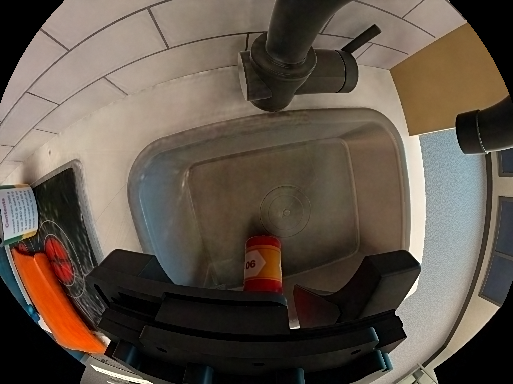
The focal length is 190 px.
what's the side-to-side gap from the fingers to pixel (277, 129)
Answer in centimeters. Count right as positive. 1.1
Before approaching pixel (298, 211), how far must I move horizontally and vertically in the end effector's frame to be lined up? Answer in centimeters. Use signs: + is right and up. 3.9, 4.2
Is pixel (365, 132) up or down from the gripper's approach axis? up
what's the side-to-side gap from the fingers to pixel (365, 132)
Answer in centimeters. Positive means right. 10.0
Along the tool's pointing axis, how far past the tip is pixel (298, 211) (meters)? 0.069
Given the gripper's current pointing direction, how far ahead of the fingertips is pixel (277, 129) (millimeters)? 23
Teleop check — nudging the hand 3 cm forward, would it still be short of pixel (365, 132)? yes
